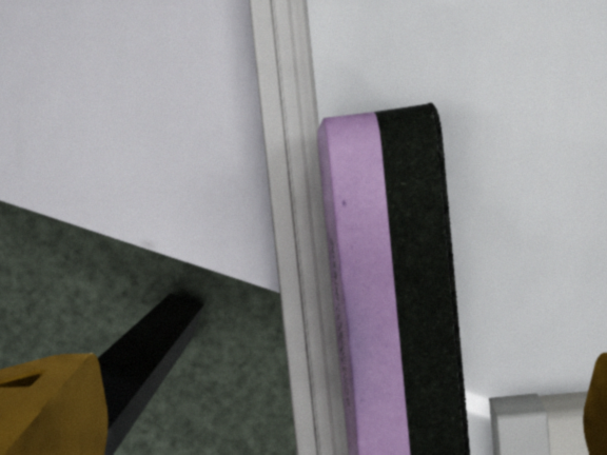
Query: Tell me the distance from the viewpoint to the purple whiteboard eraser @ [367, 253].
Result: about 16.4 centimeters
Query: Tell me the distance from the viewpoint to point [59, 283].
Result: about 82.6 centimeters
Query: Estimate depth: point [498, 222].
Result: about 21.3 centimeters
Query: How far is it from point [110, 55] over to the purple whiteboard eraser @ [367, 253]?
Result: about 11.2 centimeters
